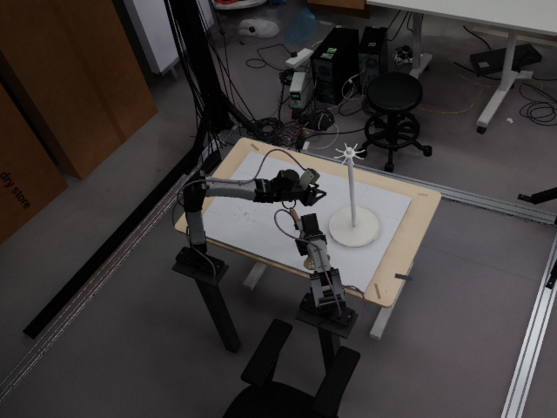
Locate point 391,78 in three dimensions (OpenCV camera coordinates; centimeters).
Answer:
(62.9, -72.6, 331.0)

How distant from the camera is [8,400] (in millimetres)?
2957

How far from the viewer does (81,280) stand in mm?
3282

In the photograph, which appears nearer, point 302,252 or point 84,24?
point 302,252

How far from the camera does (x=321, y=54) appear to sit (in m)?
3.673

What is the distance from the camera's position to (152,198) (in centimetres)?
357.7

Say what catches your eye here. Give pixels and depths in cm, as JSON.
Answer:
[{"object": "white hook stand", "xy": [348, 233], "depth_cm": 240.0}]

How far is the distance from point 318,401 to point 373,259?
581mm

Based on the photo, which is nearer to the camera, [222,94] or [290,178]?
[290,178]

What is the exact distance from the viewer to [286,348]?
2884 millimetres

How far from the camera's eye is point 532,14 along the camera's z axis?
3.007 metres

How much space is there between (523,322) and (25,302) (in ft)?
8.495

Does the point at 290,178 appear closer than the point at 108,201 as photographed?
Yes

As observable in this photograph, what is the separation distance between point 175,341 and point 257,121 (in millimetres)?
1550

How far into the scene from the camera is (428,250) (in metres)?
3.100

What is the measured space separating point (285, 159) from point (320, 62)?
114.9 cm

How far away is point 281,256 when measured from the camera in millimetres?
2390

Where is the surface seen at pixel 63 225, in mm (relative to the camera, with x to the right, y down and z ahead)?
(-1289, 102, 3620)
